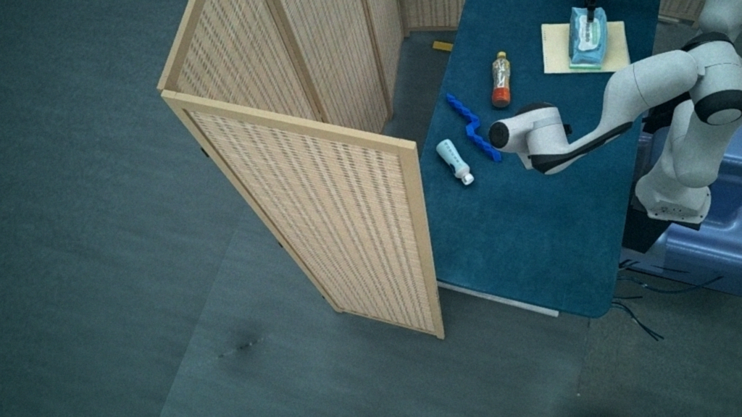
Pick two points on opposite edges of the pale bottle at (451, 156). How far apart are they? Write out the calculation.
True size: about 14.6 cm
Edge pixels: (441, 141), (464, 175)
Apparent size = sqrt((464 - 441)^2 + (175 - 141)^2) = 41 px
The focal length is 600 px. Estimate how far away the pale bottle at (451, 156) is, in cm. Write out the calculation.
Depth = focal length * true size / apparent size = 600 * 14.6 / 41 = 213.7 cm
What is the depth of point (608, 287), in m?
1.858
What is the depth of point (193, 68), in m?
1.261
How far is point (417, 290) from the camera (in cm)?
197.1
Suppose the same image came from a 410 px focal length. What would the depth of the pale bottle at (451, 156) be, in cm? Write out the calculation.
Depth = focal length * true size / apparent size = 410 * 14.6 / 41 = 146.0 cm
